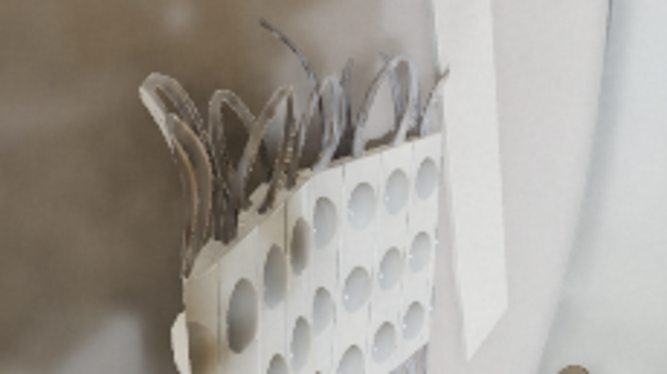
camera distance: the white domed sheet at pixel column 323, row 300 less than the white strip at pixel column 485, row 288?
yes
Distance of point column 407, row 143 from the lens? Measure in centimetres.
22.3 cm
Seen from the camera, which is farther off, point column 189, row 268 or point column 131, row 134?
point column 131, row 134
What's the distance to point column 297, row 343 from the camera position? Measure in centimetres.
16.6 cm
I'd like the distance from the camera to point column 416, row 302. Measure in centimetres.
24.3 cm
